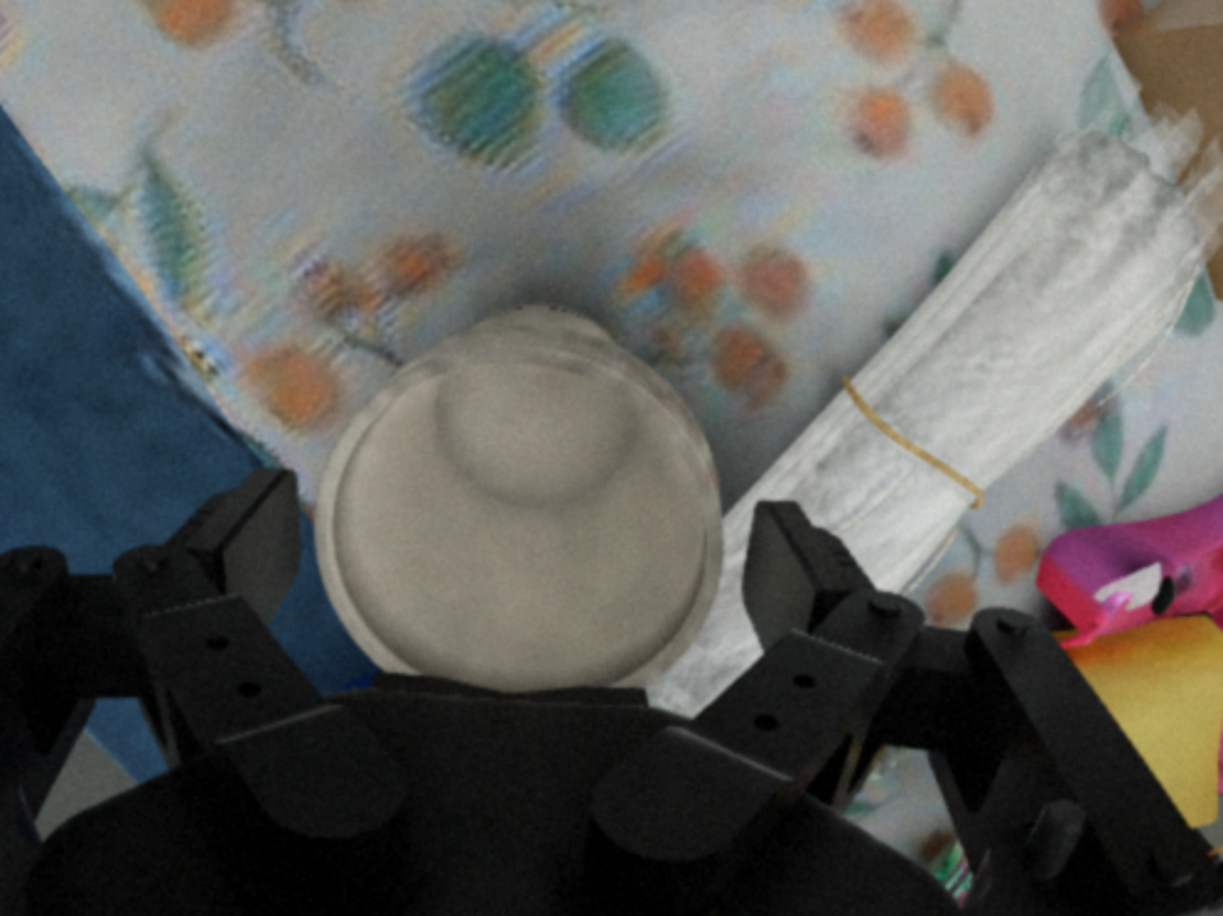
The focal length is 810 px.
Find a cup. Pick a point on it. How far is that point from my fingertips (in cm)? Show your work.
Where the fingertips would meet: at (524, 522), depth ≈ 15.2 cm
Cup: at (467, 492), depth ≈ 21.5 cm
Forward = object depth - fingertip depth = 21.5 - 15.2 = 6.3 cm
Right of the fingertips ≈ -1.9 cm
Down from the fingertips ≈ 0.5 cm
Distance = √(forward² + right² + down²) = √(6.3² + (-1.9)² + 0.5²) = 6.6 cm
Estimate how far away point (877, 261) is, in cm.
22.4
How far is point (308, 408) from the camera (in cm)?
22.2
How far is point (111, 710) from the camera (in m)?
0.261
